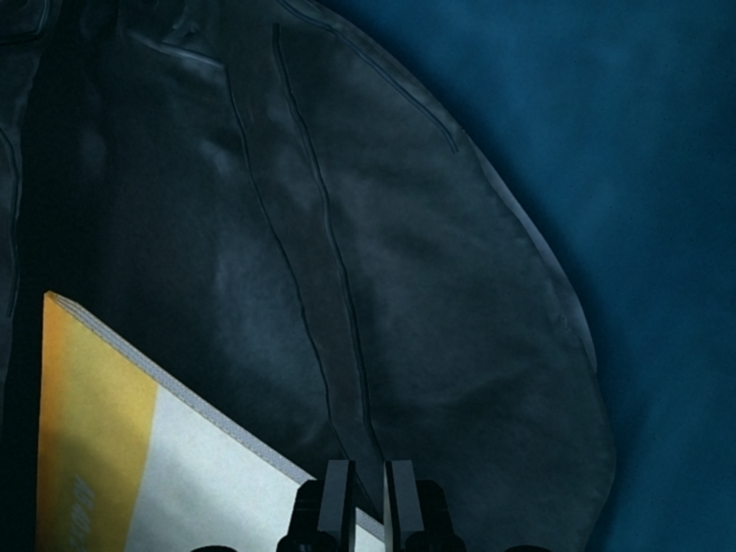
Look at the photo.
1. How much distance lies between point x=399, y=103 and point x=609, y=483, point to point? Measure in cm.
12.2
2. What distance separates point x=26, y=254 from the camera? Measure in cm.
33.1
3. Calculate the distance from point x=702, y=548 to point x=256, y=75. Measure in cm.
19.7
4. How far is point x=689, y=64 from me, looking through this camera? Measure in cm.
21.0
5. I need to know if point x=702, y=548 is closer than 30 cm to the camera.
Yes
6. How far back from the lens is point x=399, y=103? Measure in cm.
22.1
7. What's the depth of point x=599, y=395 in this frame? Measure in cm.
23.4
